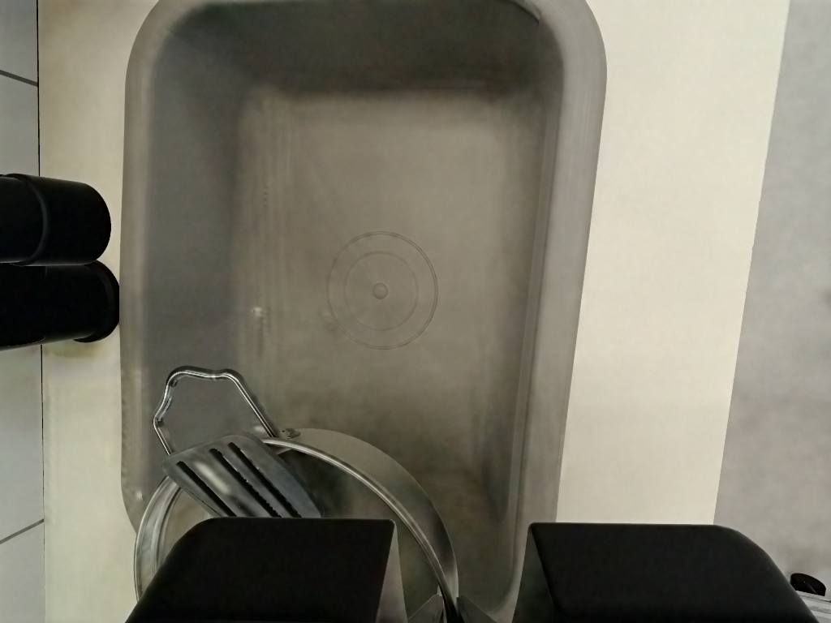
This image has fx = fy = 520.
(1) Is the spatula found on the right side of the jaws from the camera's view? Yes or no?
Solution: no
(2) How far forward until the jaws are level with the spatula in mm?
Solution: 9 mm
